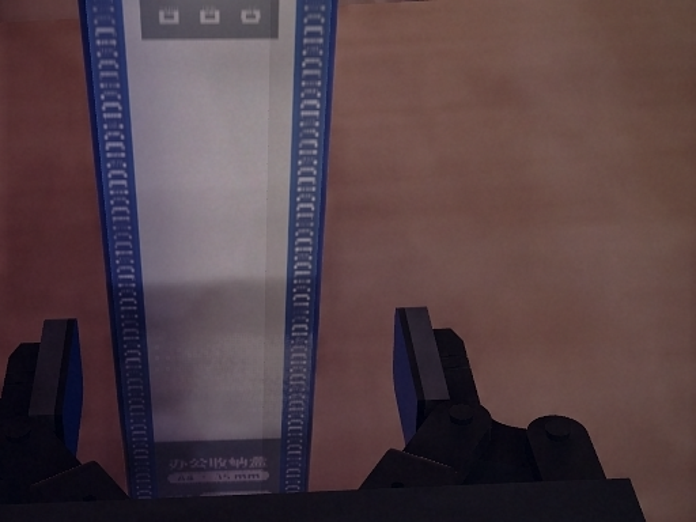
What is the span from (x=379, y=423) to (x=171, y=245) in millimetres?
252

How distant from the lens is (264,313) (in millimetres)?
274

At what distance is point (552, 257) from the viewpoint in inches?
21.84

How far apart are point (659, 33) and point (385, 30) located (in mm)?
118

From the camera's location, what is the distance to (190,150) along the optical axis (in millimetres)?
242

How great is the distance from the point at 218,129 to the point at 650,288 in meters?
0.335

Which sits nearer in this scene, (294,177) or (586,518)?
(586,518)

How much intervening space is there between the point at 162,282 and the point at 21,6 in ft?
1.291

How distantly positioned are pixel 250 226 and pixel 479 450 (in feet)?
0.226

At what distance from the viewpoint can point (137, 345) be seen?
0.278 m

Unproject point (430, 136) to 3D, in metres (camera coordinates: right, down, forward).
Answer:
(0.033, -0.049, 0.596)

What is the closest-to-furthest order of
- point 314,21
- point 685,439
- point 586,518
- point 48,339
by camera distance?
point 586,518, point 314,21, point 48,339, point 685,439

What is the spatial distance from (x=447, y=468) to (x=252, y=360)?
4.2 cm

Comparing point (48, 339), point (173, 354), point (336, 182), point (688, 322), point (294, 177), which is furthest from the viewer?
point (336, 182)

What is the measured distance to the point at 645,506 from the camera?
1.586 ft

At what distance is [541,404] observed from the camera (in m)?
0.509

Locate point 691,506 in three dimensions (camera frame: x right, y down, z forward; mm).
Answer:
(110, 79, 484)

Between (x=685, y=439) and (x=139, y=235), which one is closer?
(x=139, y=235)

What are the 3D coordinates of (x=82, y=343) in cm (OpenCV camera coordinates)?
(-9.1, 2.8, 51.8)

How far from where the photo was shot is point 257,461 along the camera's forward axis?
30.8 centimetres

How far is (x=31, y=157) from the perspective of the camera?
57.8cm

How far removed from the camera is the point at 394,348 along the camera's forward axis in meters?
0.338

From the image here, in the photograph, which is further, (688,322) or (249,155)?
(688,322)
